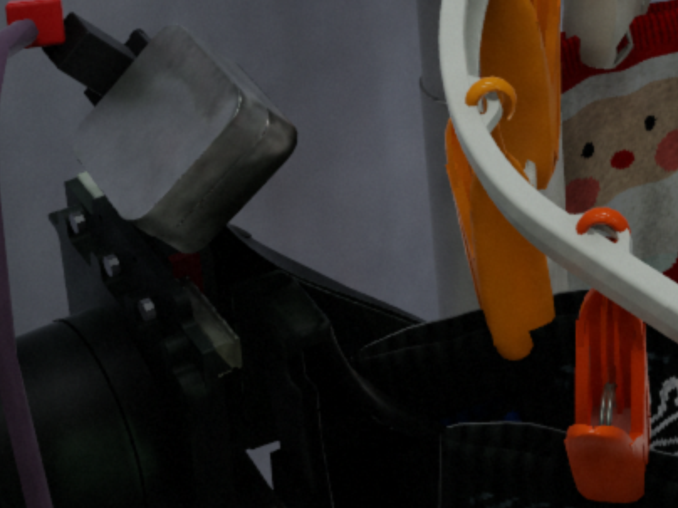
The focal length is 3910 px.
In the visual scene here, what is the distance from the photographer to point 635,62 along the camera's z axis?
1036 millimetres

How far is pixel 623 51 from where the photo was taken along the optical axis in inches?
40.58

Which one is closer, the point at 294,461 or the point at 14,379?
the point at 14,379

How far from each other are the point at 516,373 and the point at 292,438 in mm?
60

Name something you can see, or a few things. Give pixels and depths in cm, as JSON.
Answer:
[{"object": "white clip hanger", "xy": [504, 42], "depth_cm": 98.6}]

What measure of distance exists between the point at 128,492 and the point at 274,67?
1.048 ft

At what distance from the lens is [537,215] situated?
2.924ft

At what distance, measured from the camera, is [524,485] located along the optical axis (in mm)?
928

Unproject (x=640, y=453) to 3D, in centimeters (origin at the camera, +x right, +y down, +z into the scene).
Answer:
(6.9, 4.6, 90.1)

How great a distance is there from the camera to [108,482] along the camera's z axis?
0.951 m

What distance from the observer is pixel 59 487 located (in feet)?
3.102

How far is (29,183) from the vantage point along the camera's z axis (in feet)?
3.885

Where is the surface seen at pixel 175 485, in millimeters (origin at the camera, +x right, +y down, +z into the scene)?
(-40, 57, 961)

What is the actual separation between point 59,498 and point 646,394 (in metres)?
0.147

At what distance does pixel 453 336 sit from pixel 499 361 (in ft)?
0.043

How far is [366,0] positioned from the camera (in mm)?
1272
